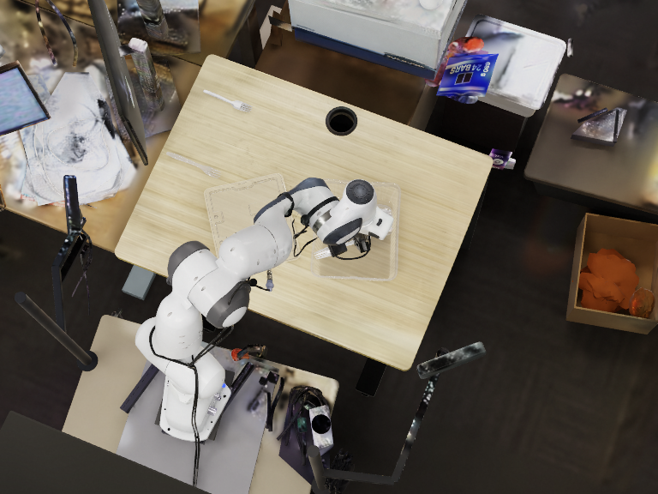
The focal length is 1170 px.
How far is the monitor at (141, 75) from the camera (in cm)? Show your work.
Real span: about 20.4 cm
Edge pixels: (106, 85), (169, 68)
Apparent span = sqrt((169 - 106)^2 + (85 - 68)^2) = 65 px
Distance from the camera = focal length * real span / apparent span = 1170 * 20.4 / 65 = 367.2 cm
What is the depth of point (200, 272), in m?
2.615
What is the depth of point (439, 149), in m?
3.382
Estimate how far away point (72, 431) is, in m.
3.252
